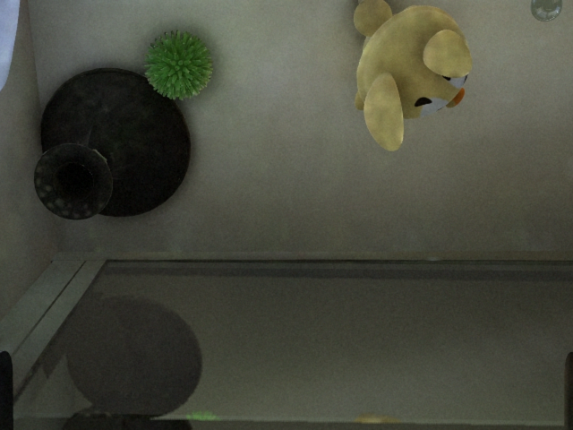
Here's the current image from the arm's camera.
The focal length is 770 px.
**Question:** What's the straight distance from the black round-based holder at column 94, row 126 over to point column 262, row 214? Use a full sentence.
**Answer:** The distance separating the black round-based holder at column 94, row 126 and point column 262, row 214 is roughly 11.8 centimeters.

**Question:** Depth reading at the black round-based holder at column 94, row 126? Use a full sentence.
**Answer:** From the viewpoint of this photo, the black round-based holder at column 94, row 126 is 46.0 centimeters away.

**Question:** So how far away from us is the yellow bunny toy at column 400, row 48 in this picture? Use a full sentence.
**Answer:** The yellow bunny toy at column 400, row 48 sits 37.0 centimeters from the camera.

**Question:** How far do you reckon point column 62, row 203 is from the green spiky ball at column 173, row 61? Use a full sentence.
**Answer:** distance from point column 62, row 203 to the green spiky ball at column 173, row 61 is roughly 10.1 centimeters

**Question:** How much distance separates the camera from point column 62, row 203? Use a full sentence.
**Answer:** The z-distance from the camera to point column 62, row 203 is 40.5 centimeters.

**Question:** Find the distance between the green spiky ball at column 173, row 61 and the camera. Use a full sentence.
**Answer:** Looking through the camera, the green spiky ball at column 173, row 61 is about 43.4 centimeters away.

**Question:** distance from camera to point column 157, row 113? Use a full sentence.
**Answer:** The estimated depth of point column 157, row 113 from the camera is 47.1 centimeters.

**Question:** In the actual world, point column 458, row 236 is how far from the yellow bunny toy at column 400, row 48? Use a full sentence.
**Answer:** The yellow bunny toy at column 400, row 48 lies at a distance from point column 458, row 236 of about 16.8 centimeters.

